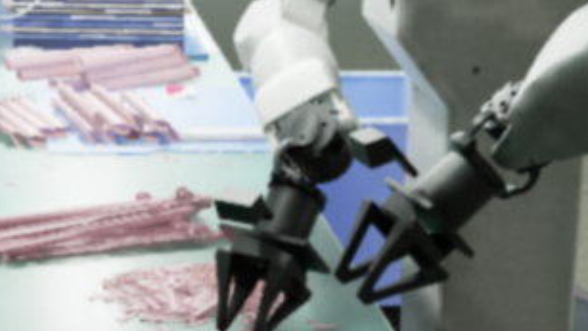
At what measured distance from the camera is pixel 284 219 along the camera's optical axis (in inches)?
52.96

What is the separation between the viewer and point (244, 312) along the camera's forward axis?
1.419 m

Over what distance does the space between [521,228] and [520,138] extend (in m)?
0.312

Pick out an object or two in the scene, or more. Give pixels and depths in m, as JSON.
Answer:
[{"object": "long pink channel", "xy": [156, 211], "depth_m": 1.652}]

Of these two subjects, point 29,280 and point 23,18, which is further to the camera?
point 23,18

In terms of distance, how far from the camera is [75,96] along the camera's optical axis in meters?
2.248

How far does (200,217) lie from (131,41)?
1.197m

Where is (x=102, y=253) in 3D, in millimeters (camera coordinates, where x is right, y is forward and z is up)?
(-225, 1585, -104)

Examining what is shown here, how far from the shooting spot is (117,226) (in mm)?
1621

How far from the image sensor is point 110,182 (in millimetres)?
1913

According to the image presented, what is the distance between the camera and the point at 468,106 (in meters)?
1.452

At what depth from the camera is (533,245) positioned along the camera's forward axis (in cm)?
150.3

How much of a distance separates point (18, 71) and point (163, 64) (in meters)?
0.292

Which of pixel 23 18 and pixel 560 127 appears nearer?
pixel 560 127

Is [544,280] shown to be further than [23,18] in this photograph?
No

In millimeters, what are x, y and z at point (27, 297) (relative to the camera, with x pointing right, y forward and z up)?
(-287, 1447, -143)

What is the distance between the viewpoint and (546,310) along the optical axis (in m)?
1.525

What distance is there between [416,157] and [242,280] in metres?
0.325
